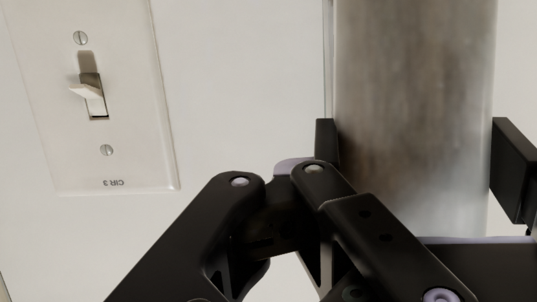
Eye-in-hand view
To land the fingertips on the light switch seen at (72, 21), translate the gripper six inches to the left, one inch up and three inches forward.
